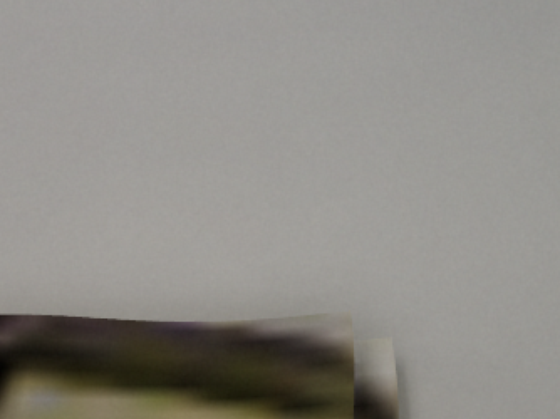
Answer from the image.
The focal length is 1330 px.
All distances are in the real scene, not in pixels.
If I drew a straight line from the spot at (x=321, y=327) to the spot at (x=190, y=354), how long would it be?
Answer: 1.2 centimeters
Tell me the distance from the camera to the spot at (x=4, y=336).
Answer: 11.5 centimeters
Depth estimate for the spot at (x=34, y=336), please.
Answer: 11.5 centimeters
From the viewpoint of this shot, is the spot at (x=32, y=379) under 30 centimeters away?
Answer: yep
